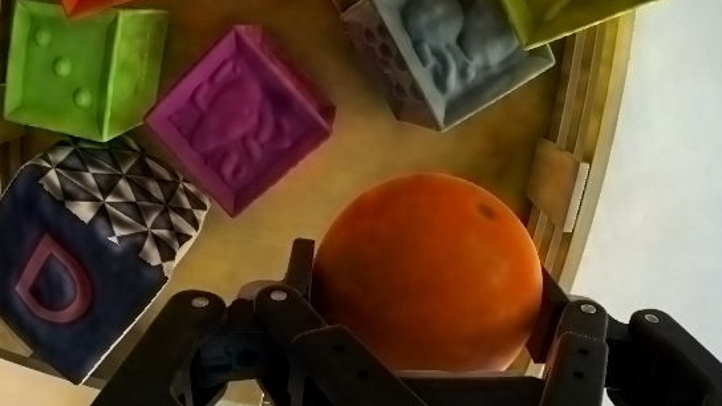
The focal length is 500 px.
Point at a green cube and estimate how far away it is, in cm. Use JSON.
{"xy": [106, 67], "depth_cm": 18.2}
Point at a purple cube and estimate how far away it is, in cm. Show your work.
Pixel: (210, 130)
Endpoints: (194, 63), (291, 170)
Span in pixels = sqrt((291 - 194)**2 + (170 - 63)**2) = 144 px
Physical span ~ 5.4 cm
Depth = focal length * physical span / span in pixels = 500 * 5.4 / 144 = 18.8 cm
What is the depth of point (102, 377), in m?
0.23
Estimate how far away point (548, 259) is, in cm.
21.6
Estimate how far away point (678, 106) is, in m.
0.23
